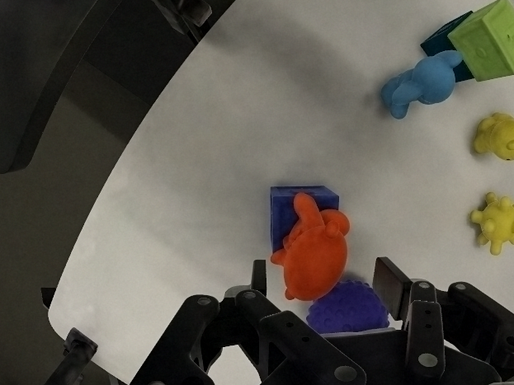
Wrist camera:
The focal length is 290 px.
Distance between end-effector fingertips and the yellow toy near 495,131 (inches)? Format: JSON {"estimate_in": 9.2}
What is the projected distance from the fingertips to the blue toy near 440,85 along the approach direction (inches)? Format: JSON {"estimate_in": 1.5}
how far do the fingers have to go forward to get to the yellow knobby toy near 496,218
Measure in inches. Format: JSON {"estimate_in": 3.4}
